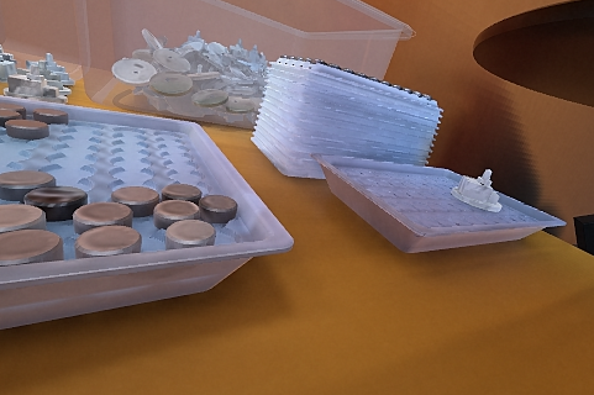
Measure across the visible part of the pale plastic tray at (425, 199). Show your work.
Physical size ≈ 12.3 cm
Edge pixels: (342, 200), (551, 226)
Apparent size = √((551 − 342)² + (226 − 200)²) = 211 px
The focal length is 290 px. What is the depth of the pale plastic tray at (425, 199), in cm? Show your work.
Depth = focal length × physical size ÷ apparent size = 290 × 12.3 ÷ 211 = 16.9 cm
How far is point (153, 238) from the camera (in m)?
0.072
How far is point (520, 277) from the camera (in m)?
0.141
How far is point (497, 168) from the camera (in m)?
1.114
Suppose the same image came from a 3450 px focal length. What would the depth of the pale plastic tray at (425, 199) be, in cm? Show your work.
Depth = focal length × physical size ÷ apparent size = 3450 × 12.3 ÷ 211 = 201.1 cm
